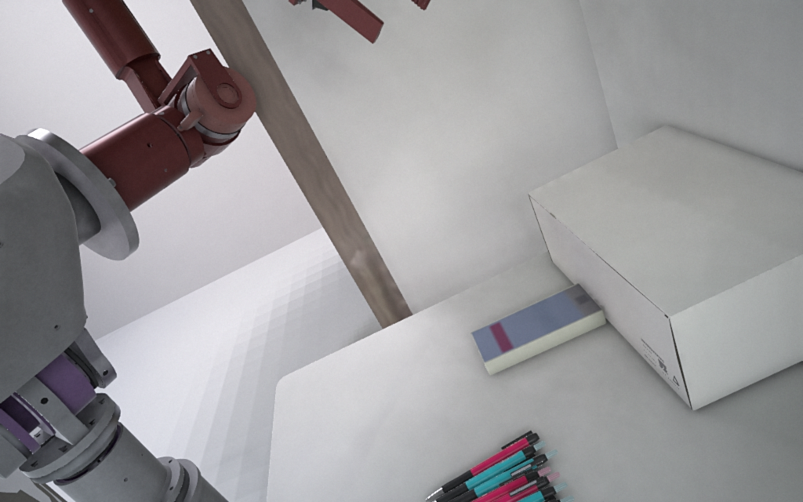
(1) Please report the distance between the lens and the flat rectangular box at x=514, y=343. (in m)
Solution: ~0.660 m
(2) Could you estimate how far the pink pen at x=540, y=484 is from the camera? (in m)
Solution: ~0.508 m
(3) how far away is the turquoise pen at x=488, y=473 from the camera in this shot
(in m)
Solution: ~0.541 m
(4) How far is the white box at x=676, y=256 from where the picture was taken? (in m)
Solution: ~0.514 m
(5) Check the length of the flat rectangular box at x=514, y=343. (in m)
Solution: ~0.156 m
